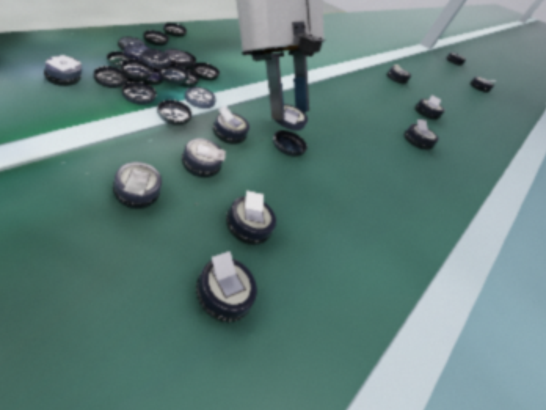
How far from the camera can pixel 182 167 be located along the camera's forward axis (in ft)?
1.444

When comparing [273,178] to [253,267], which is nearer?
[253,267]

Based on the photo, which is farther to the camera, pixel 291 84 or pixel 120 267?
pixel 291 84

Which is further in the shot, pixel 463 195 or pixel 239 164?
pixel 463 195

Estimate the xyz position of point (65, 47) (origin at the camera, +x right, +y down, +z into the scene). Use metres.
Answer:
(-0.372, -0.279, 0.507)

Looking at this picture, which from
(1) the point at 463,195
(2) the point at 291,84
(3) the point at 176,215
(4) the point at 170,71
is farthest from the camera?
(2) the point at 291,84

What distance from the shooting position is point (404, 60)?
1.137m

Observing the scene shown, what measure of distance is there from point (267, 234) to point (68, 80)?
1.204ft

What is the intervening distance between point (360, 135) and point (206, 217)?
0.392 m

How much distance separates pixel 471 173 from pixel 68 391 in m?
0.721

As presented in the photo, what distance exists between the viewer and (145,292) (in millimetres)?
316

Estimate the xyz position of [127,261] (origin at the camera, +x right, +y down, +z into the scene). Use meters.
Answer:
(-0.145, 0.054, 0.326)

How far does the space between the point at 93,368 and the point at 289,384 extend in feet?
0.527

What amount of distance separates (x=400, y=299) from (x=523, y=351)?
0.126 meters

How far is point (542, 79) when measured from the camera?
1.525 m

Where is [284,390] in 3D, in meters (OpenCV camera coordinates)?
(0.001, 0.145, 0.324)

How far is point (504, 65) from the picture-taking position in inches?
59.81

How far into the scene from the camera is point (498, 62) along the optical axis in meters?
1.529

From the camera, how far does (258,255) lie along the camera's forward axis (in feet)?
1.315

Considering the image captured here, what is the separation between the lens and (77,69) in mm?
441

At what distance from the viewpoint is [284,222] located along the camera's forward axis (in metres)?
0.451

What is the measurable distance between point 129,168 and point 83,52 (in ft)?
1.071

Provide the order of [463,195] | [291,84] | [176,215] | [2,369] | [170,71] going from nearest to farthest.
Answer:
[2,369] < [176,215] < [170,71] < [463,195] < [291,84]
